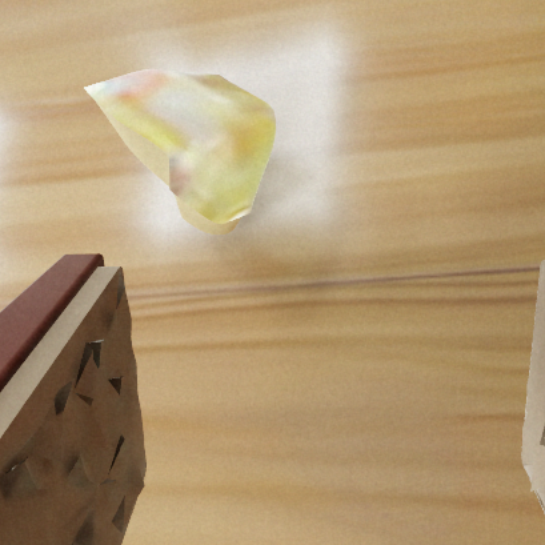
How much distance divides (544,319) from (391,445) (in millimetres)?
175

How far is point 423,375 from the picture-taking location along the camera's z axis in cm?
23.7

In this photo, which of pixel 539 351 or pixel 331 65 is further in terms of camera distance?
pixel 331 65

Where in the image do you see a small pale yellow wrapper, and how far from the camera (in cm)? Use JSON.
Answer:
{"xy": [179, 115], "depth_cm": 27.1}

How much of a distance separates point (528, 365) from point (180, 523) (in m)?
0.127

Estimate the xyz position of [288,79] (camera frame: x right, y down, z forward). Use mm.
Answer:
(7, -81, 316)

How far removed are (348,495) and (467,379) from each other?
5.2cm

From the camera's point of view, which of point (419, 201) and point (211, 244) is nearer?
point (419, 201)

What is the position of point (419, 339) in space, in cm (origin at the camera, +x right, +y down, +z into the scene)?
(4.8, 2.2, 24.3)

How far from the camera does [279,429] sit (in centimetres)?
25.3

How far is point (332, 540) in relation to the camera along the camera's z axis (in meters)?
0.229

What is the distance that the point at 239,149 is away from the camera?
0.864 ft

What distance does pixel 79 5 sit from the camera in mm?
401

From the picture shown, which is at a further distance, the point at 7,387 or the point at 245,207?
the point at 245,207

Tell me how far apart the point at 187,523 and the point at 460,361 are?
10.6cm

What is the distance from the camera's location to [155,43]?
36.3 centimetres

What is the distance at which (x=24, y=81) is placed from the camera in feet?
1.295

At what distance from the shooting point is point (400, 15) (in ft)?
0.997
